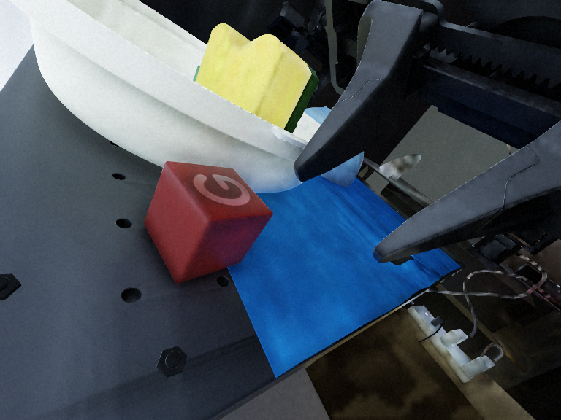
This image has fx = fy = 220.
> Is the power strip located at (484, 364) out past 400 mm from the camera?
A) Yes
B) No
A)
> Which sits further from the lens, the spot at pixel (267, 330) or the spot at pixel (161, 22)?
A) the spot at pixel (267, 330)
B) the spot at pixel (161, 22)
B)
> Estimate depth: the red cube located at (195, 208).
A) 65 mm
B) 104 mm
A)
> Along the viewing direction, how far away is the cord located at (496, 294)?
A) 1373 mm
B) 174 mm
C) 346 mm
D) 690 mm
D)
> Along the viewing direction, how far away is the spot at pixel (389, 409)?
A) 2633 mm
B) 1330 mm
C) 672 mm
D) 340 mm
C)
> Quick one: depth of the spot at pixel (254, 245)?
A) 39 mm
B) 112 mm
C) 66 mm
B)
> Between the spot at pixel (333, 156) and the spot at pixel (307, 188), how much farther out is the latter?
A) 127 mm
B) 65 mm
A)
